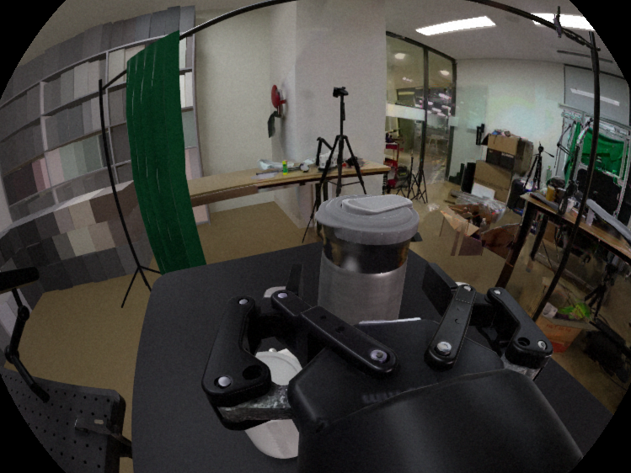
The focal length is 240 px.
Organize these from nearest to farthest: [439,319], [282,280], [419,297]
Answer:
[439,319]
[419,297]
[282,280]

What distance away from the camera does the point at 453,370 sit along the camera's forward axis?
0.210 ft

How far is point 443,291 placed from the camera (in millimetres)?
126

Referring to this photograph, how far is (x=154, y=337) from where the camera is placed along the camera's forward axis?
350 millimetres

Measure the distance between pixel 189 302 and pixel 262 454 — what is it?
0.342 metres

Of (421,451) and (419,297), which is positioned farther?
(419,297)

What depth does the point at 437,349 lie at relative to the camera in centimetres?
6.8

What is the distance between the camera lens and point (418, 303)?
44.0 cm

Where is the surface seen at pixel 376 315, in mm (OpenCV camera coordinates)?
(53, 70, 198)

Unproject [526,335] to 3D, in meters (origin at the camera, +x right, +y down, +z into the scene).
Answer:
(0.090, 0.042, 0.067)

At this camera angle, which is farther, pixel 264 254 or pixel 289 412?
pixel 264 254

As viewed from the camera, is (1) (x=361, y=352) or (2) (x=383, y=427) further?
(1) (x=361, y=352)

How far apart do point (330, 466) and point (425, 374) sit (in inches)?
1.91

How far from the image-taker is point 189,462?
17.0cm

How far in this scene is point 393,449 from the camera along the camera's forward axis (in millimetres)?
27

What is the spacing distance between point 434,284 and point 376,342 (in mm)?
85

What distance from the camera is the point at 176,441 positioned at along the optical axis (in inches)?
7.54

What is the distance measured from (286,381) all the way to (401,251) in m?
0.140

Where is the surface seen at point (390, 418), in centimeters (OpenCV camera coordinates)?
(1.4, 3.4, 3.3)

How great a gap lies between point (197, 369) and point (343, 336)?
0.347m

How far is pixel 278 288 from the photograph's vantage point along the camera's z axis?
0.129 metres

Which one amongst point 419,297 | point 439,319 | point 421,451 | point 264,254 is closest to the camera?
point 421,451

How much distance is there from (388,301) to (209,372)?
0.543 feet
